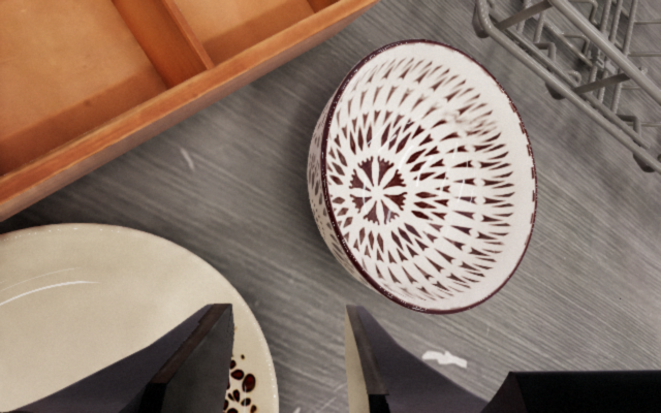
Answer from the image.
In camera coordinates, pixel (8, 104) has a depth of 19.5 cm.
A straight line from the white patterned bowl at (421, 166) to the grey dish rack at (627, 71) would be 10.0 cm long.
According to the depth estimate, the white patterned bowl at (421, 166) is 27.2 cm from the camera.
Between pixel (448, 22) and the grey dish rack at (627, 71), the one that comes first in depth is the grey dish rack at (627, 71).
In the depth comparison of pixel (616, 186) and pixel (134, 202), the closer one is pixel (134, 202).
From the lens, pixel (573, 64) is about 37.0 cm away.
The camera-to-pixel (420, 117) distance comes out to 26.4 cm.
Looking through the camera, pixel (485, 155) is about 26.4 cm away.
